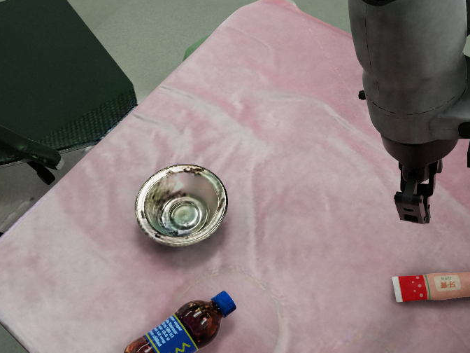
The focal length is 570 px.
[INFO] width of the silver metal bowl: 13 cm
